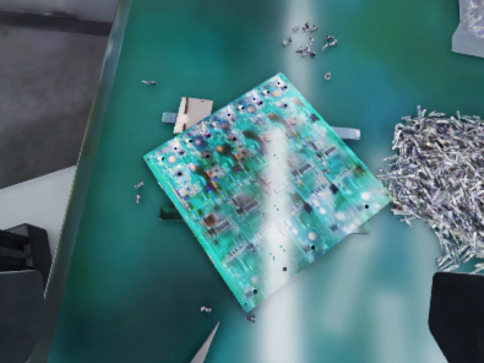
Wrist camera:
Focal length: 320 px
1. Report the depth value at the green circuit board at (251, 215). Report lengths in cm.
25.4 cm
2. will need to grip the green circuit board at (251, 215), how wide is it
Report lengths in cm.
14.7 cm
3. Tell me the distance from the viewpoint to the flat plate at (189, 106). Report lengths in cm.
28.6 cm
